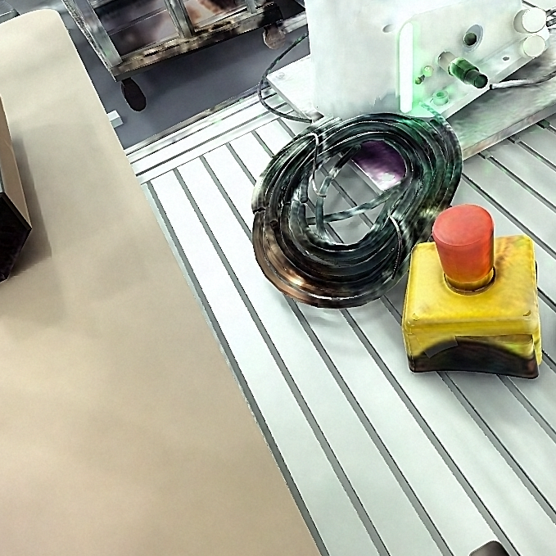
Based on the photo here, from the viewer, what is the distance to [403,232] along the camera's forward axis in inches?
17.63

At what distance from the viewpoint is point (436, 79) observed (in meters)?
0.529

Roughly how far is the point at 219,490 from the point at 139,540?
3.5 centimetres

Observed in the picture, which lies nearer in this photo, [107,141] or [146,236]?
[146,236]

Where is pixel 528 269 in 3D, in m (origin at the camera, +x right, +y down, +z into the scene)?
(0.154, -0.005, 0.376)

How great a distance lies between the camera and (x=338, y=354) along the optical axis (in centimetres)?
43.4

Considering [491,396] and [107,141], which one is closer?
[491,396]

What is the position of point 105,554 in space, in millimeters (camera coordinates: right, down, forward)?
(-66, 105, 236)

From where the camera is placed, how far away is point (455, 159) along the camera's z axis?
0.481 meters

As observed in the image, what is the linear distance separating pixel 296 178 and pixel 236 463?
31.1 cm

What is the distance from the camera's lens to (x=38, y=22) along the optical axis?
2.020 feet

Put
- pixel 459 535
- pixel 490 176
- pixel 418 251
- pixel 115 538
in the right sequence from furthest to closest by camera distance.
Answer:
pixel 490 176 → pixel 418 251 → pixel 459 535 → pixel 115 538

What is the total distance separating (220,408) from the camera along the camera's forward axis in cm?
26.6

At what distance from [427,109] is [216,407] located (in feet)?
1.184

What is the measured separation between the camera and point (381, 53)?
0.498 m

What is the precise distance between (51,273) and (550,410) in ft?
0.999

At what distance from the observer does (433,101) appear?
52.8 centimetres
